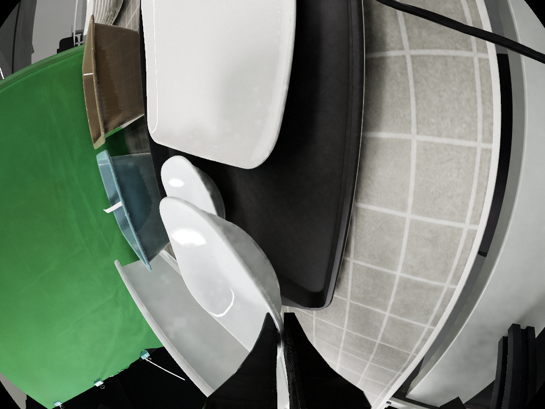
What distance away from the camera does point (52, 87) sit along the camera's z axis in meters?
0.307

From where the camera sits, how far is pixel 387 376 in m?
0.185

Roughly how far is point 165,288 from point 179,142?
33.8cm

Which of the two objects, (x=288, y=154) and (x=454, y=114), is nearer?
(x=454, y=114)

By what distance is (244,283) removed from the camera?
0.534 ft

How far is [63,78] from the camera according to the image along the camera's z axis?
0.321m

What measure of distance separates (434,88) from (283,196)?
0.444 ft

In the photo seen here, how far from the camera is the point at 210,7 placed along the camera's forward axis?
0.137 meters

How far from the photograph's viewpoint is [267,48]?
0.127m

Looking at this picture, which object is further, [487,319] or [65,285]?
[65,285]

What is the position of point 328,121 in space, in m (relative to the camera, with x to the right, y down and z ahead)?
(0.035, -0.052, 0.131)

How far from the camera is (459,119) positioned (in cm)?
8.1

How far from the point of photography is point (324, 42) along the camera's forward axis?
0.108 meters

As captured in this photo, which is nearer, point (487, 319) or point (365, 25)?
point (365, 25)

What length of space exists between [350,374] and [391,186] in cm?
26.7

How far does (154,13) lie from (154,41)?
0.134 feet

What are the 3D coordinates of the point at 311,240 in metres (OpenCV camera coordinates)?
(0.032, 0.030, 0.181)
